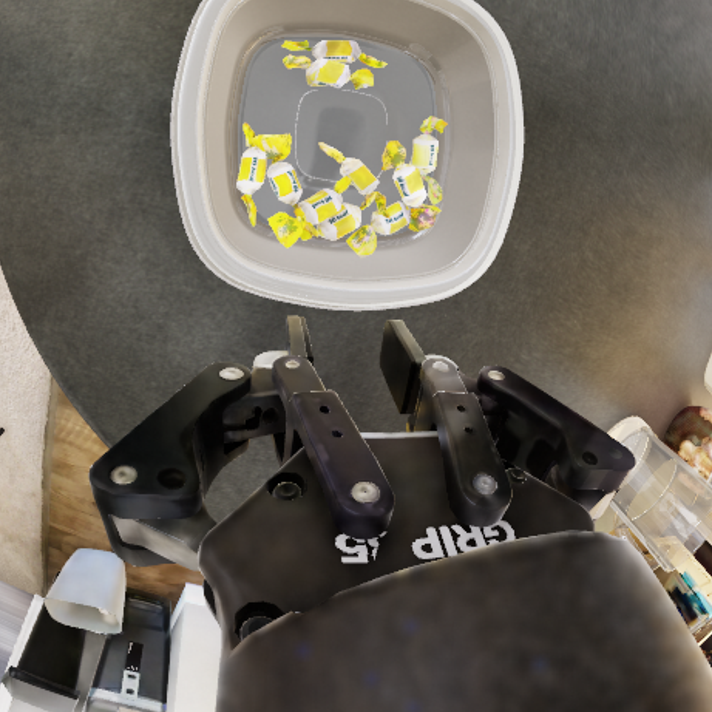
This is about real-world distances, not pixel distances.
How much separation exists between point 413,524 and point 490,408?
0.06m

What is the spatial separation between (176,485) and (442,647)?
0.194 ft

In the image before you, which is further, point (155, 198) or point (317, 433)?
point (155, 198)

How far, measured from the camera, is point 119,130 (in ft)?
0.61

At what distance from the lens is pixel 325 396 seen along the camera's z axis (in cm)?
10.2

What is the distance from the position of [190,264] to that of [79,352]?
0.10 meters

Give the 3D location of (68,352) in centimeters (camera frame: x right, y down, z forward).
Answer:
(-18.9, 0.2, 23.2)

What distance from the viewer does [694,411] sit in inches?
16.27

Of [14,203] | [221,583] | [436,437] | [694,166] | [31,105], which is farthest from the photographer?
[694,166]

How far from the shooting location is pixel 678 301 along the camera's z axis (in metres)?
0.36

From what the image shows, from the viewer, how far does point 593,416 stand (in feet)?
1.25

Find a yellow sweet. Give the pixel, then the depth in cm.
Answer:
(317,73), 19.1 cm

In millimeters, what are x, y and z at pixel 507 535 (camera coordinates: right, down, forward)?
(32, 36, 77)

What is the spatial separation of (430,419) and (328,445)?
39 mm

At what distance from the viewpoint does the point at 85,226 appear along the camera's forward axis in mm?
203

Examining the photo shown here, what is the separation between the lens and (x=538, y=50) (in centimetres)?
22.3

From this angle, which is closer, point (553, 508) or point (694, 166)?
point (553, 508)

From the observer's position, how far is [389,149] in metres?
0.22
